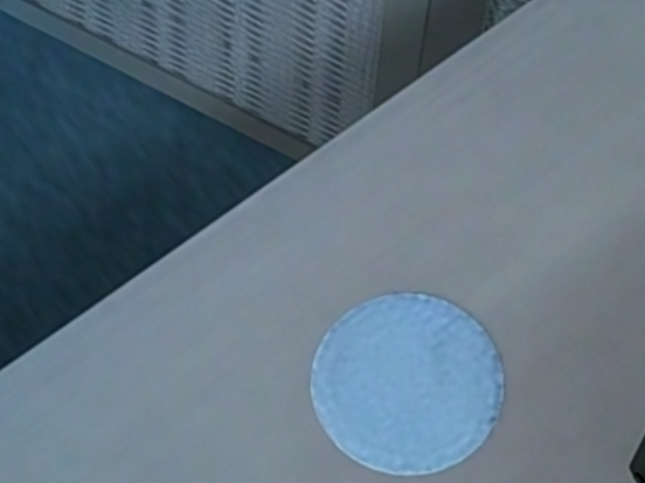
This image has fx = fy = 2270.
What distance is the round disc at pixel (x=427, y=383) from the camera at (inches)? Number only.
35.1
distance pixel (x=346, y=434) and the round disc at pixel (x=427, y=383)
Give it in inches. Number only.
1.5
is pixel (x=418, y=42) behind pixel (x=346, y=434) depth-wise
yes
the depth at pixel (x=600, y=291) (inches)? Number only.
35.9
Depth of pixel (x=224, y=216) from the viewer (inches)? Number only.
36.3
For this photo, is pixel (x=288, y=78) or pixel (x=325, y=230) closer to the camera?
pixel (x=325, y=230)
